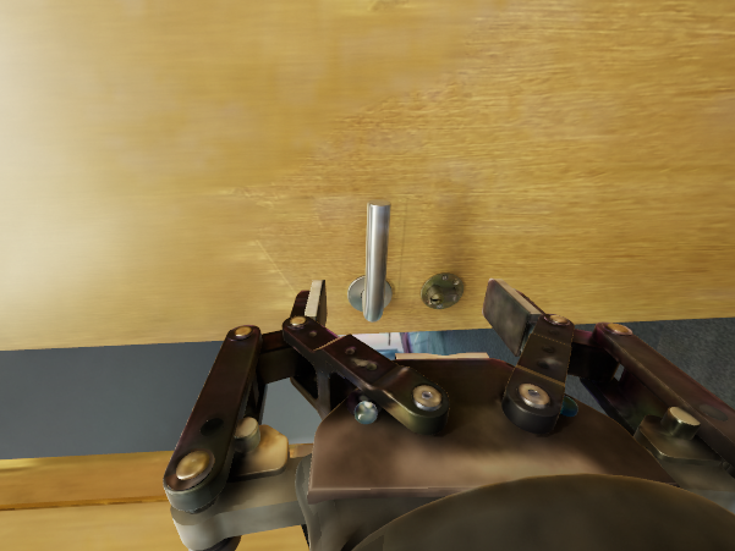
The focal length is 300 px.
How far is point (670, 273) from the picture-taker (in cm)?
34.6

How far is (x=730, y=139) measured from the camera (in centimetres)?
27.5

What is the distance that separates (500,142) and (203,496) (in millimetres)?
301

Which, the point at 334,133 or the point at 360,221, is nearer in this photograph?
the point at 334,133

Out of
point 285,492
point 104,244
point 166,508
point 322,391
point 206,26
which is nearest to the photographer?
point 285,492

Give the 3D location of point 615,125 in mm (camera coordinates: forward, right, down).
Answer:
(263, 215, -131)

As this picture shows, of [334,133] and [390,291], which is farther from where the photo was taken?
[390,291]

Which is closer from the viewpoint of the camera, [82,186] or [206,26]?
[206,26]

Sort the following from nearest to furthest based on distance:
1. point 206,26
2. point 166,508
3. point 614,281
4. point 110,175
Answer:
point 166,508, point 206,26, point 110,175, point 614,281

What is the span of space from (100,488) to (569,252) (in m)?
0.45

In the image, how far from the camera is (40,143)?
243 millimetres

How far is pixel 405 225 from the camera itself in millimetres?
298

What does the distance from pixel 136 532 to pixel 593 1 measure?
45.2cm

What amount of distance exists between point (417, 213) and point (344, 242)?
7.8 centimetres

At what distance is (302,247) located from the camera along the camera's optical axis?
0.996 ft

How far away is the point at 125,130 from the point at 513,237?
365 mm

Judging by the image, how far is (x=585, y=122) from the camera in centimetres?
26.1

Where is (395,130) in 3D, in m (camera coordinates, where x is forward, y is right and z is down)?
(0.254, 0.024, -0.124)

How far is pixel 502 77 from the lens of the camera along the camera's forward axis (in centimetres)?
24.0

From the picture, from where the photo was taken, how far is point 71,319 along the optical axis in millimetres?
331

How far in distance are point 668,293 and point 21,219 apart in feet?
2.25

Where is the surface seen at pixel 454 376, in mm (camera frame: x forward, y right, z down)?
(87, 25, 29)

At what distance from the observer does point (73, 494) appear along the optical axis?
20.2 cm
